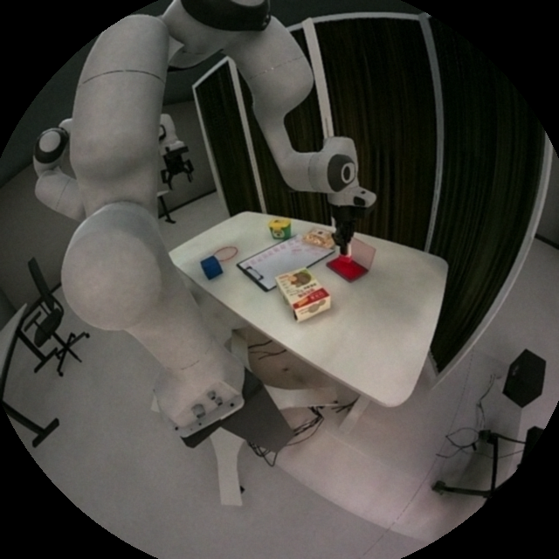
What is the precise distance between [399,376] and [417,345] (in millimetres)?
95

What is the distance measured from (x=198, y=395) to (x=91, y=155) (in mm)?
368

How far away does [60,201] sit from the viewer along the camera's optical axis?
0.33m

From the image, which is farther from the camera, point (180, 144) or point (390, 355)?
point (180, 144)

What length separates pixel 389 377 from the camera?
14.14 inches

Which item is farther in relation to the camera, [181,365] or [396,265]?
[396,265]

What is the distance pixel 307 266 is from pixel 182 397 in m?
0.54

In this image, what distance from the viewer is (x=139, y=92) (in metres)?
0.11

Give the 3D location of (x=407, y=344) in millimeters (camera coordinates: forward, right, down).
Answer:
(407, 296, 150)

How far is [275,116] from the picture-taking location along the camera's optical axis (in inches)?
11.80

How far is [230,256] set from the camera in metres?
0.86

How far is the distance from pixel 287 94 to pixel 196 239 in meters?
0.97

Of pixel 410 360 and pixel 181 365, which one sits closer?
pixel 181 365

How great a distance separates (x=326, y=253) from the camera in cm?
74.4

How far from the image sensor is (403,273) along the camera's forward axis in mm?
594

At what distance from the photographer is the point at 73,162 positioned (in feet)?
0.37

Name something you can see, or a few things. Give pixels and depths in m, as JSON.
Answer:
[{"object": "blue block", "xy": [210, 264], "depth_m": 0.724}]

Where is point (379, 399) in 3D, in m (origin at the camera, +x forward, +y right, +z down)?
(0.329, 0.194, 0.233)
